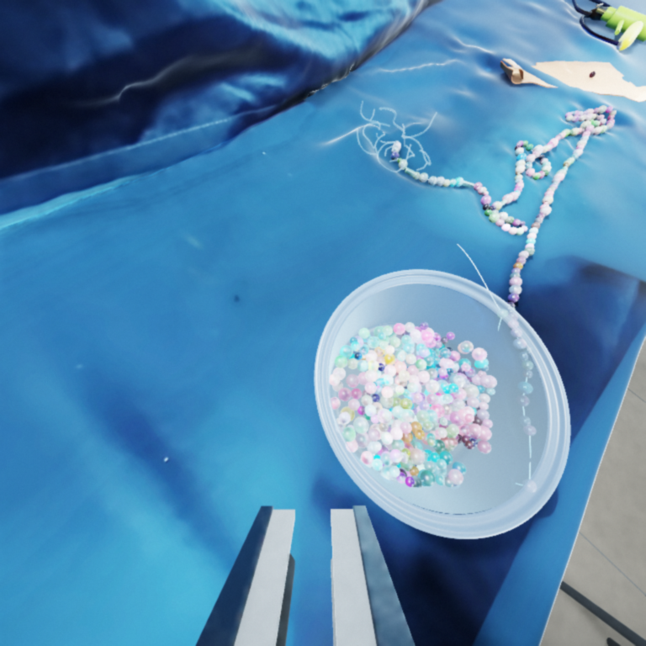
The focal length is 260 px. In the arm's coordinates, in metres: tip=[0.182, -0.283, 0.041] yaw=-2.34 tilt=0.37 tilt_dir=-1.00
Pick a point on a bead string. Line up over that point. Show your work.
Bead string: pixel (514, 279)
Going straight down, the gripper lands at: (305, 489)
Error right in the picture ≈ 0.192 m
Error up in the picture ≈ 0.167 m
Picture right, in the arm's axes = (cos(yaw), sin(yaw)) = (cos(-2.34), sin(-2.34)) = (-0.696, -0.718)
Picture up, in the arm's axes = (-sin(yaw), cos(yaw)) = (0.718, -0.696)
Move = error right × picture right + error up × picture up = 0.192 × (-0.696, -0.718) + 0.167 × (0.718, -0.696) = (-0.014, -0.254) m
Goal = tip + move = (0.182, -0.283) + (-0.014, -0.254) = (0.168, -0.537) m
Distance to move = √((-0.014)² + (-0.254)²) = 0.254 m
Lined up to begin with (within 0.02 m)? 0.254 ≥ 0.02, so no
